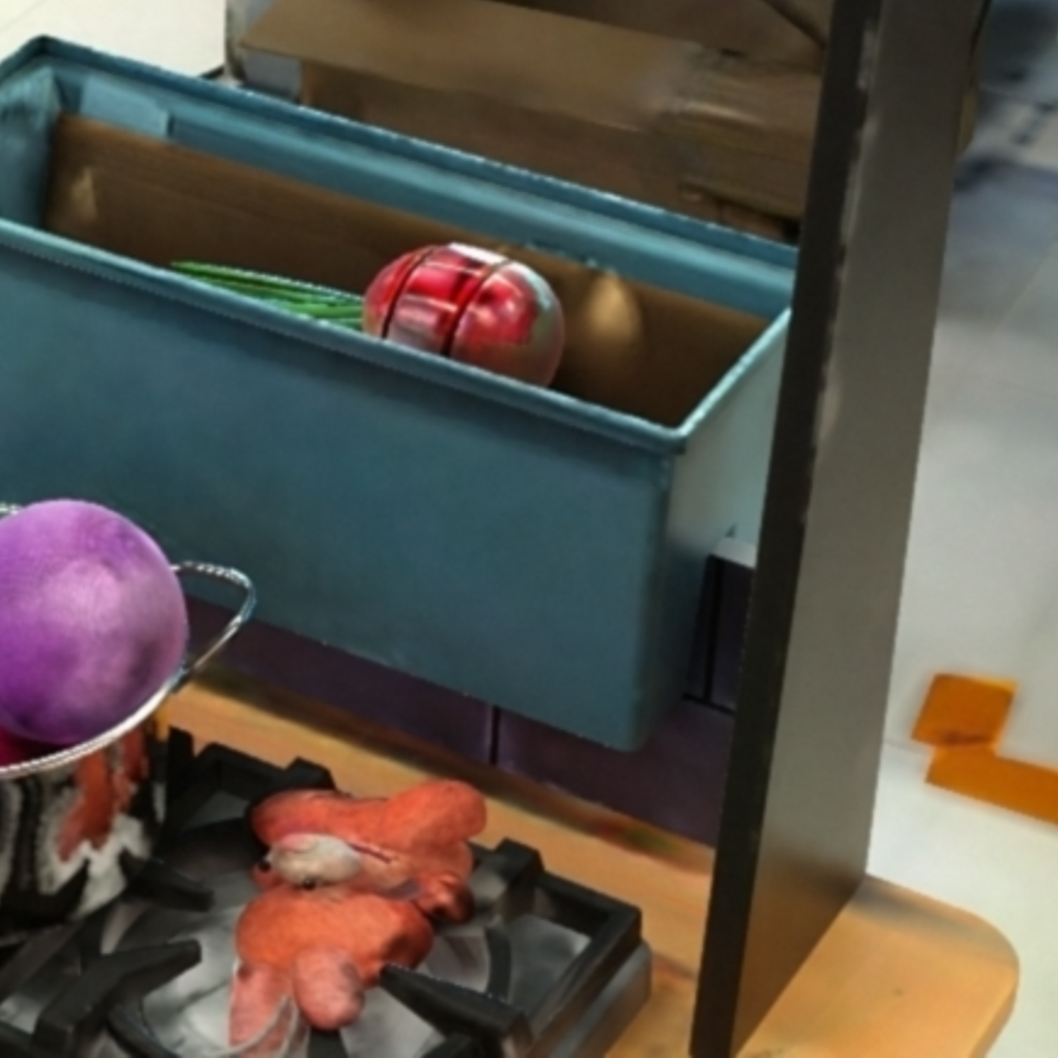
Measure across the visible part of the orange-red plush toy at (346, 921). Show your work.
Real size ~ 5.0 cm
Endpoints: (248, 902), (435, 940)
Apparent size = sqrt((435 - 248)**2 + (940 - 902)**2) = 191 px
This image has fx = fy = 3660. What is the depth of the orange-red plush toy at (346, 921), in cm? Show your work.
Depth = focal length * real size / apparent size = 3660 * 5.0 / 191 = 95.8 cm
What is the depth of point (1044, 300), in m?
2.450
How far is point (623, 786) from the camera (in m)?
1.049
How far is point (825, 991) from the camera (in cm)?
99.1
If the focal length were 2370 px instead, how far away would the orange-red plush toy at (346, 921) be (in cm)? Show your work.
Depth = focal length * real size / apparent size = 2370 * 5.0 / 191 = 62.0 cm
